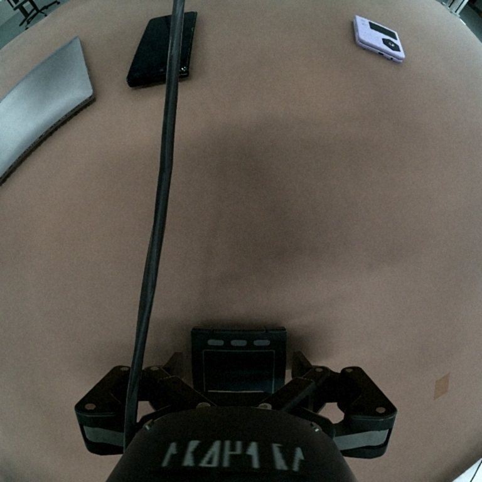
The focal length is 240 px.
For the TCP to reach pixel (109, 48), what translation is needed in the TCP frame? Reply in plain English.
The displacement from the fingertips to pixel (109, 48) in the end-effector frame is 19.0 centimetres to the left, 38.3 centimetres up and 0.5 centimetres forward.

